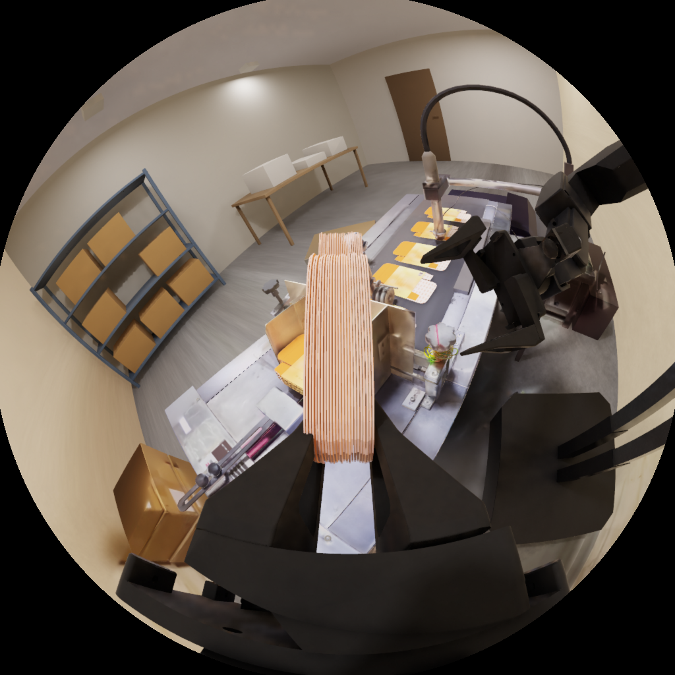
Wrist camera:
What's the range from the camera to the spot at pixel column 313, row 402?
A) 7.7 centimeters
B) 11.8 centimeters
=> A
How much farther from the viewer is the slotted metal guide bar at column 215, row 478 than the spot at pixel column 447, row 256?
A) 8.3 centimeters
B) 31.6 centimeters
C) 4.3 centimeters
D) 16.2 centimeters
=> A
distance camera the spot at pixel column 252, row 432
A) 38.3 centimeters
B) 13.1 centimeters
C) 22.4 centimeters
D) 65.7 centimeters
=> A
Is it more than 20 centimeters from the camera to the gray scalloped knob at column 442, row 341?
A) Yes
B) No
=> A
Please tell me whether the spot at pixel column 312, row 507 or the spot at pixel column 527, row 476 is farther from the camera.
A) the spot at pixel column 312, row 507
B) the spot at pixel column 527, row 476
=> B
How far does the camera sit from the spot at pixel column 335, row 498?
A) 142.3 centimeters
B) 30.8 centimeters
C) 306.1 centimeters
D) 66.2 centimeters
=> B
